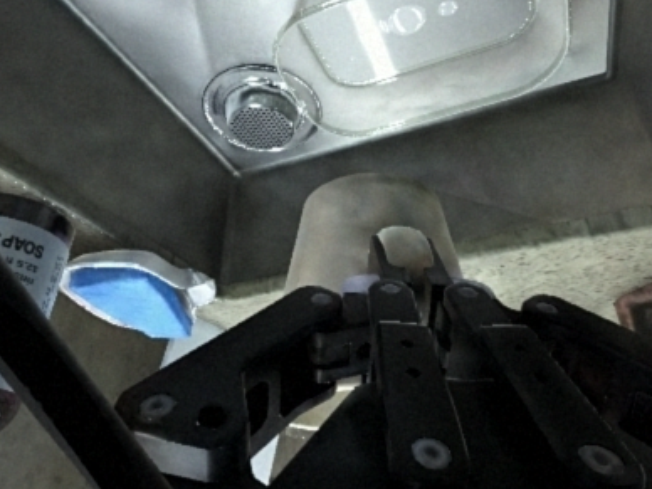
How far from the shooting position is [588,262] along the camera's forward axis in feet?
1.346

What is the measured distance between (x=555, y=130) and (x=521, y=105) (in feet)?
0.142

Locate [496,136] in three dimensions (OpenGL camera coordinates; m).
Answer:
(0.157, 0.100, -0.446)

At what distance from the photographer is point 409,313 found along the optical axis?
0.116m

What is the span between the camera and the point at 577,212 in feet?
1.265

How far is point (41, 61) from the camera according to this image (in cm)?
34.3

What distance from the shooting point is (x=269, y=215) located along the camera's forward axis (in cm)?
51.9

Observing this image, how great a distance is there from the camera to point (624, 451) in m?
0.075

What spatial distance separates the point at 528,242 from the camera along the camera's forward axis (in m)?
0.391

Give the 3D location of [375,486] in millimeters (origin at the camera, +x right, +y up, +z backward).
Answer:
(8, -36, -75)

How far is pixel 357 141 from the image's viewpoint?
507 millimetres

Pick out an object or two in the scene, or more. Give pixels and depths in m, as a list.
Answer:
- clear container (395, 44): 0.399 m
